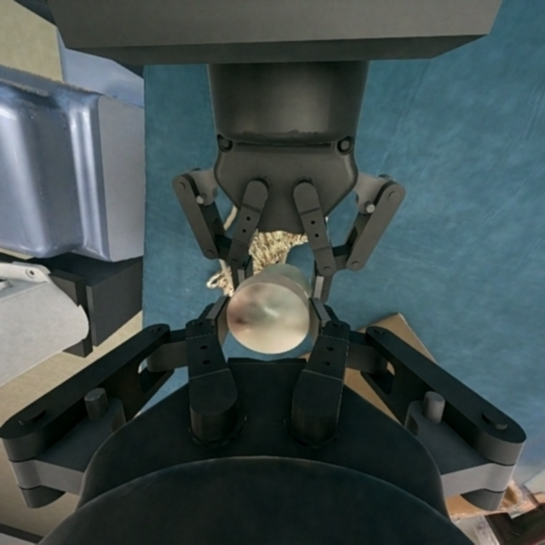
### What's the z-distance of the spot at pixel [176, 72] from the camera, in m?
The depth is 0.239m.

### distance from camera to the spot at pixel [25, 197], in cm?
29.7cm from the camera.

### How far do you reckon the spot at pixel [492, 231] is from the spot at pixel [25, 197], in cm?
About 59.5cm apart.

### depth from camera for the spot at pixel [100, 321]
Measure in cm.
It's about 42.1cm away.

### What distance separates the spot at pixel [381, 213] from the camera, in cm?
Roughly 12.8cm.

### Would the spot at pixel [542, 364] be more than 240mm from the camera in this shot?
yep

